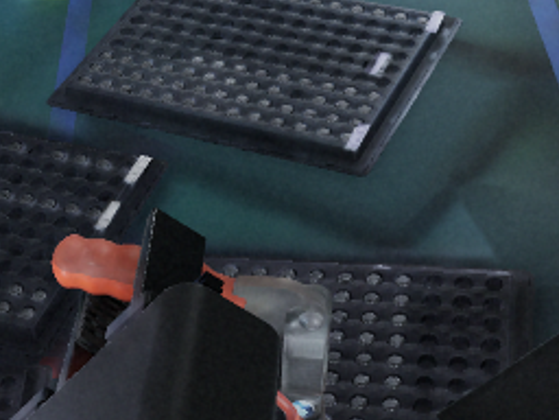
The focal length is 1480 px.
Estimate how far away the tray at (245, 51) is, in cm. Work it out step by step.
True span ≈ 27.3 cm
Opposite edges: (111, 28), (416, 98)
Apparent span = √((416 - 111)² + (98 - 28)²) = 313 px
Distance from the camera = focal length · true span / apparent span = 1480 · 27.3 / 313 = 129.1 cm
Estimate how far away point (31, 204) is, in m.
1.111
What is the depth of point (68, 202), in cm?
110.7
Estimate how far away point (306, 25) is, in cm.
124.3
